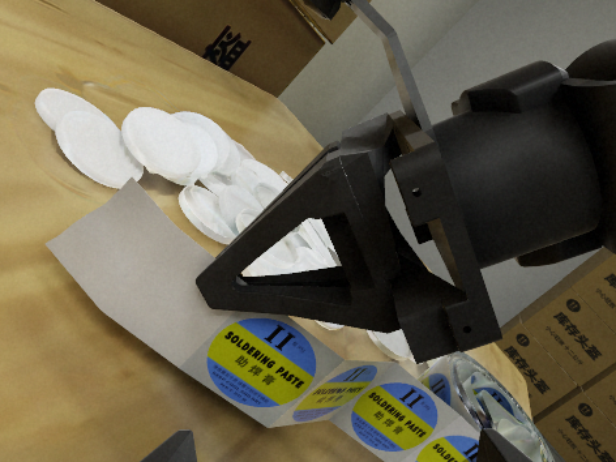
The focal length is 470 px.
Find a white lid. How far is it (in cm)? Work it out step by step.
Position in the image: (159, 129)
Endpoints: (130, 112), (191, 173)
Span in pixels = √((191 − 130)² + (173 − 112)²) = 86 px
Actual span ≈ 5.5 cm
Depth = focal length × actual span / span in pixels = 470 × 5.5 / 86 = 30.1 cm
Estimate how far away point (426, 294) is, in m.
0.151
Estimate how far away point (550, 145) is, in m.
0.147
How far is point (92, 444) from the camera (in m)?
0.165
